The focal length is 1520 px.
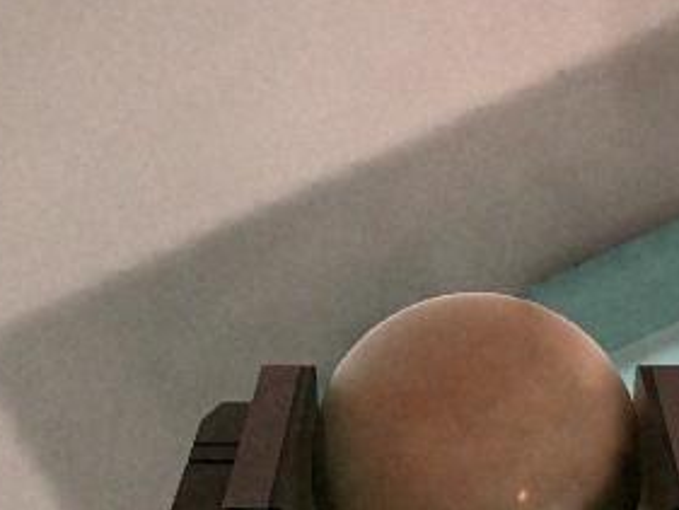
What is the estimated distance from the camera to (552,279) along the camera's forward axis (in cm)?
44.0

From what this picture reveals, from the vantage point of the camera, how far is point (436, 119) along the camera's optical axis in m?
0.42

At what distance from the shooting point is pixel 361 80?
1.370 ft

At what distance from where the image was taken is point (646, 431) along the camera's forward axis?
18.6cm

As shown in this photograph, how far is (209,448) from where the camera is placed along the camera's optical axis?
187mm

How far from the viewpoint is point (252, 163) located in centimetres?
42.0

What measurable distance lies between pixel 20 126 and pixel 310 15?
0.08 meters

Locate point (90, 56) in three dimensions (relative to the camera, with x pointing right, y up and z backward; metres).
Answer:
(-0.065, 0.052, -0.404)

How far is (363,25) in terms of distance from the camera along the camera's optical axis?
0.41 meters

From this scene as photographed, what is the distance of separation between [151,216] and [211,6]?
2.37 inches

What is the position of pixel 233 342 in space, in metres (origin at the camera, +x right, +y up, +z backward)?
(-0.030, -0.025, -0.437)

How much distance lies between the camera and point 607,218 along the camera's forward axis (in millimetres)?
443

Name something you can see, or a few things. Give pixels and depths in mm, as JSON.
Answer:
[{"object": "brown egg", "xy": [506, 508], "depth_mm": 171}]
